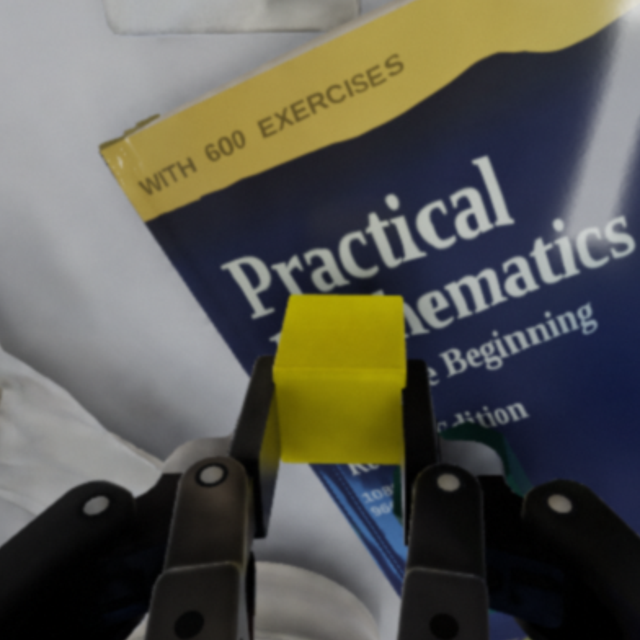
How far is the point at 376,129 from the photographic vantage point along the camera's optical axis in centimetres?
15.7

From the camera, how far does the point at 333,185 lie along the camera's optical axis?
0.550ft

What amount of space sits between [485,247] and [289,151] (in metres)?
0.06

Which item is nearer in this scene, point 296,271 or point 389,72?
point 389,72

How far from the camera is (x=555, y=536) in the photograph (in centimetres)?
10.4

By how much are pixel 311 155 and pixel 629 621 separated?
120mm

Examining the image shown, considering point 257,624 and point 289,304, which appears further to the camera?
point 257,624

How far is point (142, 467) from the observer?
280mm

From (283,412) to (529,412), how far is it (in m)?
0.09

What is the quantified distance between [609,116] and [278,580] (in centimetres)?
23.7

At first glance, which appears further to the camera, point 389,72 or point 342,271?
point 342,271

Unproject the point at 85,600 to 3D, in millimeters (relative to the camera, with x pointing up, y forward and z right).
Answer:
(-44, 116, -38)

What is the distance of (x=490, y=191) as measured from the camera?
16.4 centimetres

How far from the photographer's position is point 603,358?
0.19m

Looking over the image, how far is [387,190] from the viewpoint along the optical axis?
0.17 m

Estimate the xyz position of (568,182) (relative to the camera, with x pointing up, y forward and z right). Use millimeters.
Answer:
(37, 160, 67)

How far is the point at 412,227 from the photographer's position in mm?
173
